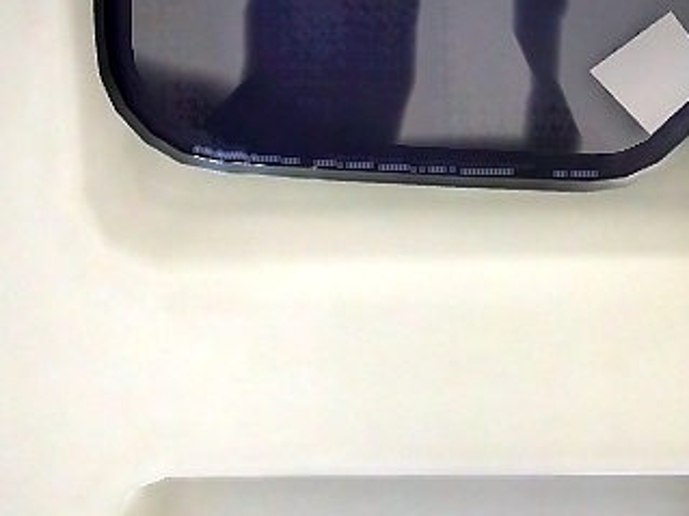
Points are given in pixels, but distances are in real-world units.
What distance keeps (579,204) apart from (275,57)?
1.18 inches

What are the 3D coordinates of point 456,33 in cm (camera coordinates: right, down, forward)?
(0.8, -1.7, 10.9)

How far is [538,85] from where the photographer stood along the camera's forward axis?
0.362ft

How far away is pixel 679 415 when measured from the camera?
0.380 feet

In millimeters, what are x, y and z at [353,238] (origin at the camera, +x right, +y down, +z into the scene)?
(1, -2, 118)

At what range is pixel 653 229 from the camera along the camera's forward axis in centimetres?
11.8

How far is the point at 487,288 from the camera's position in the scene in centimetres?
11.3

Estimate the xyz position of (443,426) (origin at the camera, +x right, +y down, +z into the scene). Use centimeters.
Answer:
(0.8, 1.4, 11.7)

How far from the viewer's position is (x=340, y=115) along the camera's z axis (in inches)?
4.38

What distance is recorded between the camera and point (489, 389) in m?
0.116

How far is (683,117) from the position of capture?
0.367 ft

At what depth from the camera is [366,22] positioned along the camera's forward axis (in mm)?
109

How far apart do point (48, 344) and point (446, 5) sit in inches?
1.61

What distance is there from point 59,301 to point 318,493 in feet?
0.106

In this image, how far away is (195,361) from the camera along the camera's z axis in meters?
0.116
